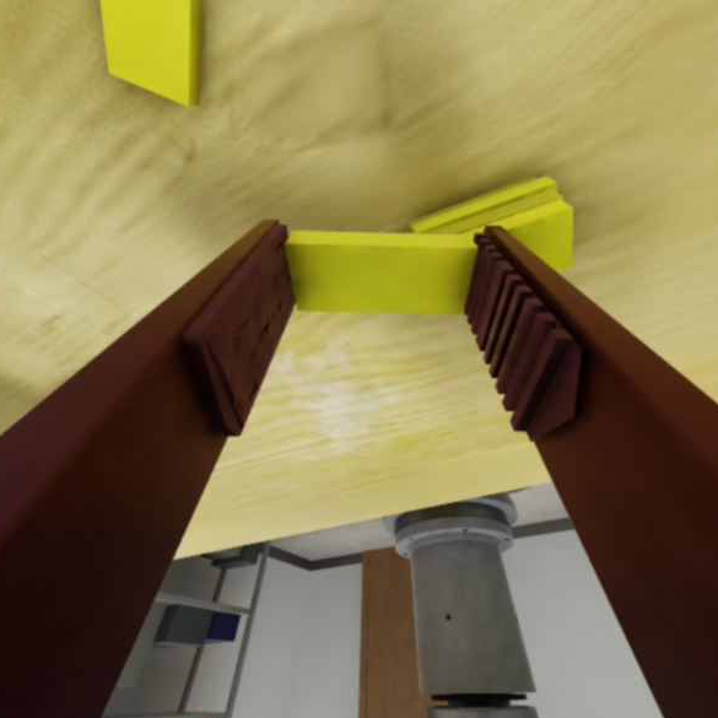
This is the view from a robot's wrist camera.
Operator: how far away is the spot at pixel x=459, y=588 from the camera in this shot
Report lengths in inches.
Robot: 12.4 inches
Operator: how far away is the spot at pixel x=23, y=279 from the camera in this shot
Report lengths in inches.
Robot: 5.4 inches
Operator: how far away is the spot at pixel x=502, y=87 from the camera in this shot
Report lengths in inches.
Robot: 2.9 inches
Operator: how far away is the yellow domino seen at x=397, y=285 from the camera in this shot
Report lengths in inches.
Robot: 2.9 inches
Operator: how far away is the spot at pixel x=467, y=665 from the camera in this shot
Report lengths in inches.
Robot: 11.2 inches
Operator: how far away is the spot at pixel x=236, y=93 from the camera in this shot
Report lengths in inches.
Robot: 3.1 inches
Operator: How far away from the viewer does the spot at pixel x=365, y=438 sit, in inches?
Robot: 8.9 inches
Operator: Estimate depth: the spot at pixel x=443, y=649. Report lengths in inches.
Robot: 11.8 inches
